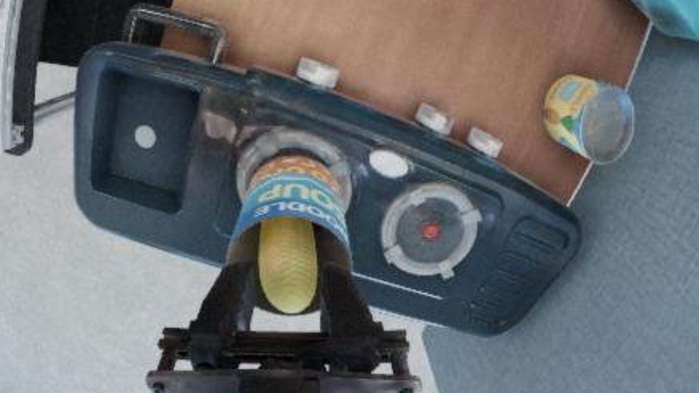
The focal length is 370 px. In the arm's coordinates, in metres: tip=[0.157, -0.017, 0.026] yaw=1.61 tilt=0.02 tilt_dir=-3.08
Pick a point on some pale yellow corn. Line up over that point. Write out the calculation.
Pale yellow corn: pixel (300, 258)
Spot straight below the gripper: (288, 266)
Gap right in the image ≈ 0.006 m
Gap up in the image ≈ 0.002 m
Image right, in the arm's axes = (cos(yaw), sin(yaw)) = (cos(1.61), sin(1.61)) = (-0.039, 0.999)
Image up, in the arm's axes = (-sin(yaw), cos(yaw)) = (-0.999, -0.039)
Move = gap right * image right + gap up * image up = 0.006 * (-0.039, 0.999) + 0.002 * (-0.999, -0.039) = (-0.002, 0.006) m
Goal = tip + move = (0.157, -0.017) + (-0.002, 0.006) = (0.155, -0.011) m
Length of the move = sqrt((-0.002)^2 + 0.006^2) = 0.006 m
Lined up before the move (within 0.02 m)? 0.006 < 0.02, so yes
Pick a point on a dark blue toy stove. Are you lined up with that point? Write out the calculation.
Dark blue toy stove: pixel (220, 126)
Spot straight below the gripper: (288, 266)
Gap right in the image ≈ -0.047 m
Gap up in the image ≈ 0.053 m
Image right, in the arm's axes = (cos(yaw), sin(yaw)) = (cos(1.61), sin(1.61)) = (-0.039, 0.999)
Image up, in the arm's axes = (-sin(yaw), cos(yaw)) = (-0.999, -0.039)
Move = gap right * image right + gap up * image up = -0.047 * (-0.039, 0.999) + 0.053 * (-0.999, -0.039) = (-0.051, -0.049) m
Goal = tip + move = (0.157, -0.017) + (-0.051, -0.049) = (0.106, -0.066) m
Length of the move = sqrt((-0.051)^2 + (-0.049)^2) = 0.071 m
Lined up (within 0.02 m)? 0.071 >= 0.02, so no
